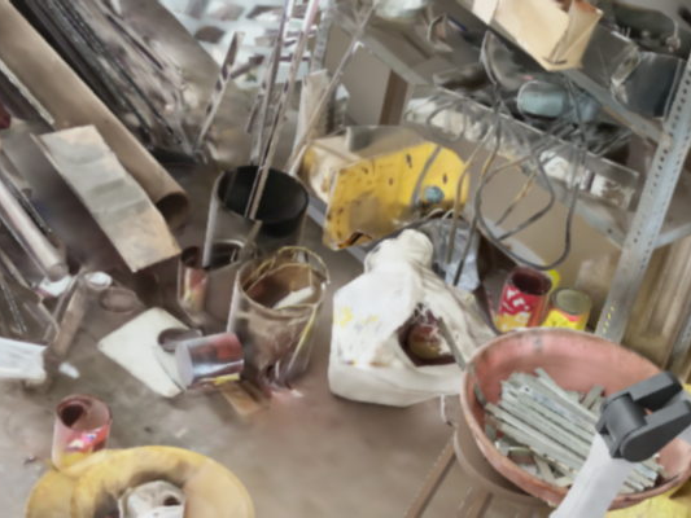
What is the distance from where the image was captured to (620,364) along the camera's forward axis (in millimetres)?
3709

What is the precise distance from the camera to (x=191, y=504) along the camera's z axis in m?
4.220

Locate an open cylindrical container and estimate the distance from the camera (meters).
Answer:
(279, 337), 4.501 meters

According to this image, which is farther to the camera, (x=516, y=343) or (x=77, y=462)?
(x=77, y=462)

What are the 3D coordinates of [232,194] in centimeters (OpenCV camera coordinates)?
(-26.8, -15.2, 471.8)

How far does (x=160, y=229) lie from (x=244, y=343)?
0.379m

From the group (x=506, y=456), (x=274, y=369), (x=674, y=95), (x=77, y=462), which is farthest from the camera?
(x=274, y=369)

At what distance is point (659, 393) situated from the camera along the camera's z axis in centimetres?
292.4

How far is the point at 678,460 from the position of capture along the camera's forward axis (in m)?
3.572

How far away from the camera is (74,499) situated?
159.68 inches

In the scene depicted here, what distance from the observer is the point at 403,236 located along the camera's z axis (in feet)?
14.412

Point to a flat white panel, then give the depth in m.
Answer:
(135, 343), 4.599 m

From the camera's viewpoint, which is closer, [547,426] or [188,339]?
[547,426]

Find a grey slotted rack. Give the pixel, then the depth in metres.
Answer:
[670,213], 4.226 metres

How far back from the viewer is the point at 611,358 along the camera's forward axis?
3.714 metres

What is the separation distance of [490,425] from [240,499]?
81.0 cm

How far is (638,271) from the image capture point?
413.9 centimetres

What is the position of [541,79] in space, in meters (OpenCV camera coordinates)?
(0.416, -0.381, 4.225)

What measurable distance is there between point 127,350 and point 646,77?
1.389 m

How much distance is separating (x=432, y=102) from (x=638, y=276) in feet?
1.930

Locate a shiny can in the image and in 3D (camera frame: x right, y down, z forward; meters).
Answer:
[205, 363], at (-0.314, 0.234, 4.452)

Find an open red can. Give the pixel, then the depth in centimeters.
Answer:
(70, 457), 421.5 centimeters
